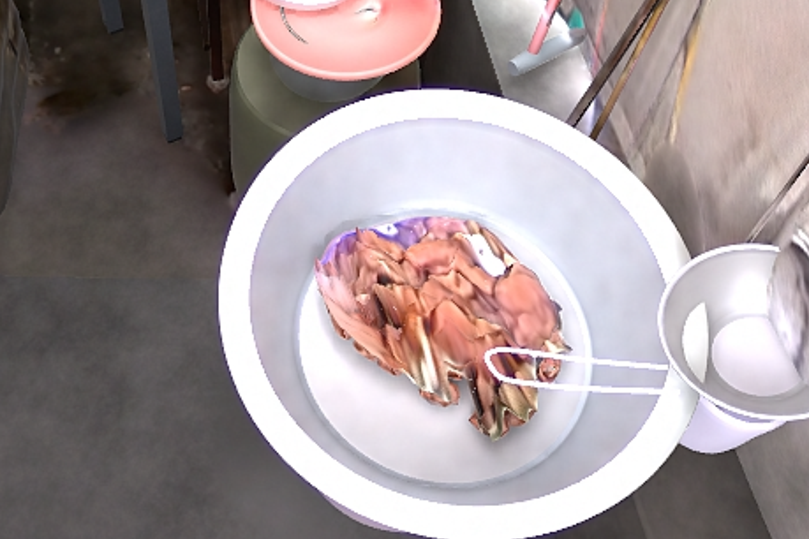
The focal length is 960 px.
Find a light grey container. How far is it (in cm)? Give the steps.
Pixel: (758, 391)
Edge pixels: (695, 257), (793, 420)
Apparent span = √((793 - 695)² + (420 - 257)²) = 190 px
Real span ≈ 27.3 cm
Depth = focal length · real span / apparent span = 960 · 27.3 / 190 = 137.9 cm
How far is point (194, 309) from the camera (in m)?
2.187
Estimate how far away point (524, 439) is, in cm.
155.3
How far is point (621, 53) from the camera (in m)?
1.658
